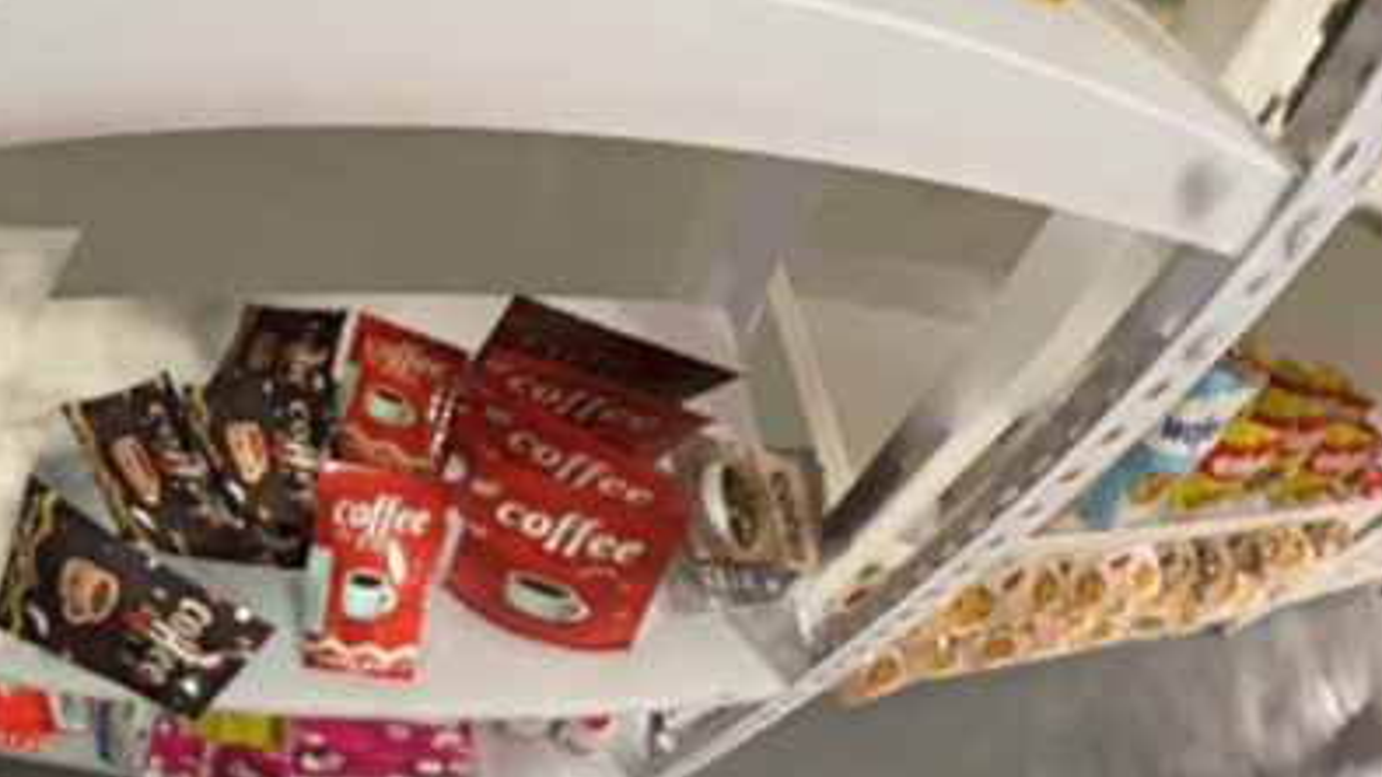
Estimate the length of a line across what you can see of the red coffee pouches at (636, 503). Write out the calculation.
Real size ≈ 29.7 cm
Edges: (318, 475), (821, 520)
Size in the image = sqrt((821 - 318)^2 + (520 - 475)^2) = 505 px
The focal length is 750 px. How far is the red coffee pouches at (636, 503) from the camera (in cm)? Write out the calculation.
Distance = focal length * real size / size in the image = 750 * 29.7 / 505 = 44.1 cm
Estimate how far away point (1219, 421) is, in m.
0.53
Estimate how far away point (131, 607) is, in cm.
39.3
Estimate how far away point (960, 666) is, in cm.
99.1
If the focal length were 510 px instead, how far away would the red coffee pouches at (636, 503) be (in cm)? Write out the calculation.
Distance = focal length * real size / size in the image = 510 * 29.7 / 505 = 30.0 cm
